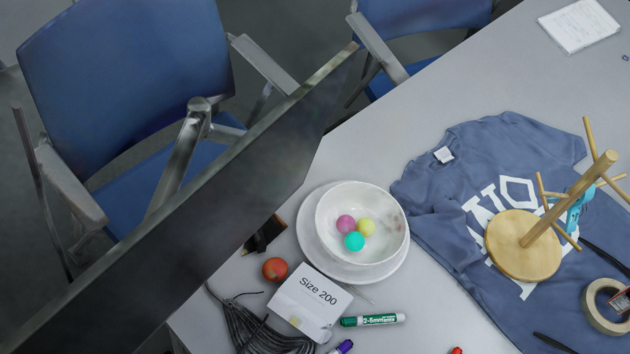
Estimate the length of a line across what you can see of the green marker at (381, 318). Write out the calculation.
True span ≈ 9.8 cm
Opposite edges: (356, 321), (407, 316)
Span in pixels = √((407 − 356)² + (321 − 316)²) = 51 px
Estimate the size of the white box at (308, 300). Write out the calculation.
True span ≈ 11.9 cm
Opposite edges: (283, 283), (337, 320)
Span in pixels = √((337 − 283)² + (320 − 283)²) = 65 px
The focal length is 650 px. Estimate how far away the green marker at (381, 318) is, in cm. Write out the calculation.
Depth = focal length × true span / span in pixels = 650 × 9.8 / 51 = 124.9 cm
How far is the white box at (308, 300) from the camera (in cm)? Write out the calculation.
Depth = focal length × true span / span in pixels = 650 × 11.9 / 65 = 119.0 cm
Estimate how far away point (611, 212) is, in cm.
142.6
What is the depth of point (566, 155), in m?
1.488
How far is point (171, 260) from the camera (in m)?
0.793
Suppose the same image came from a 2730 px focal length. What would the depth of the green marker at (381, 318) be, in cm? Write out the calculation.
Depth = focal length × true span / span in pixels = 2730 × 9.8 / 51 = 524.6 cm
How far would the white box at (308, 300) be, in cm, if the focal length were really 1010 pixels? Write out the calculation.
Depth = focal length × true span / span in pixels = 1010 × 11.9 / 65 = 184.9 cm
